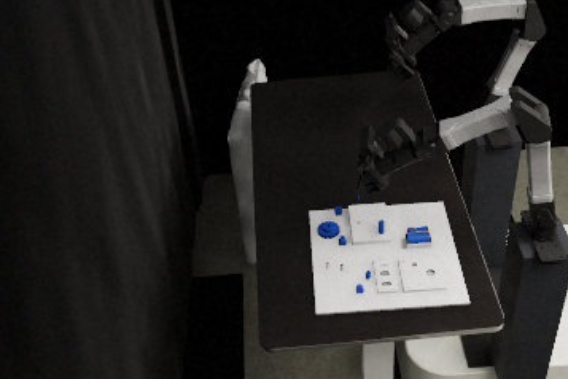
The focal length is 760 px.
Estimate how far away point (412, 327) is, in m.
1.86
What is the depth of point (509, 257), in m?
2.15
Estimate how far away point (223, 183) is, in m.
3.69
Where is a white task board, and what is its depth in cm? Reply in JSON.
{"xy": [414, 285], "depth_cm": 193.7}
